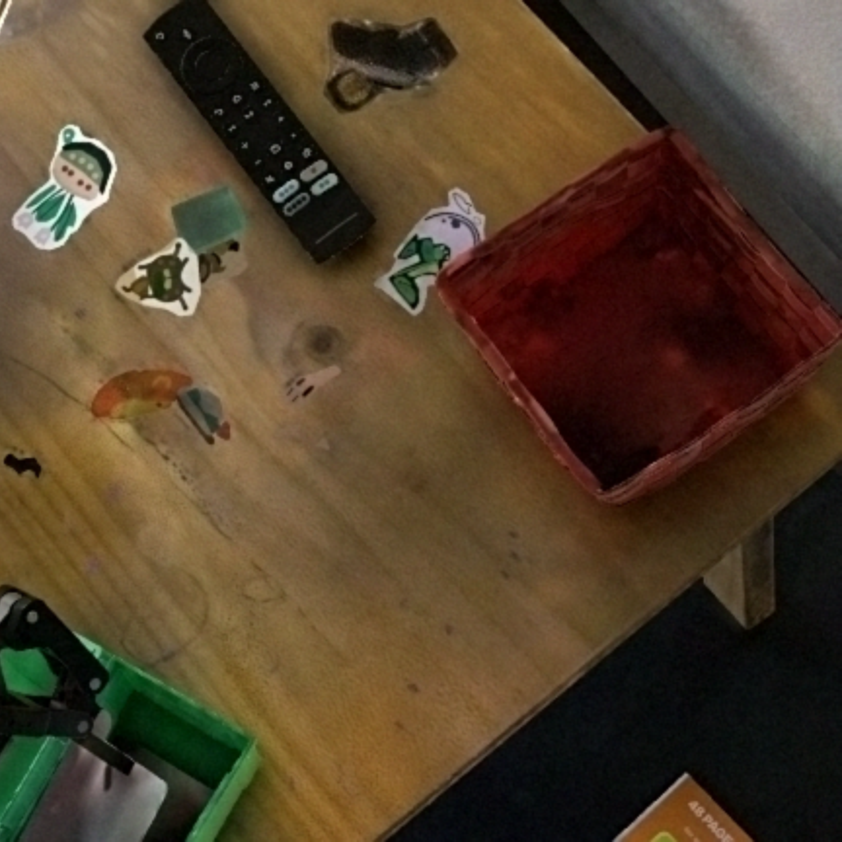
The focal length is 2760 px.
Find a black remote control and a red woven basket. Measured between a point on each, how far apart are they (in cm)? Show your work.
Black remote control: at (188, 30), depth ≈ 139.2 cm
Red woven basket: at (628, 390), depth ≈ 132.2 cm
Gap across the image ≈ 27.8 cm
Depth gap = 139.2 - 132.2 = 7.0 cm
Distance = sqrt(gap across the image^2 + depth gap^2) = sqrt(27.8^2 + 7.0^2) = 28.7 cm
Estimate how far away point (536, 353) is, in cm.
133.5
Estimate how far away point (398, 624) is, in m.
1.32
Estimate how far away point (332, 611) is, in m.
1.33
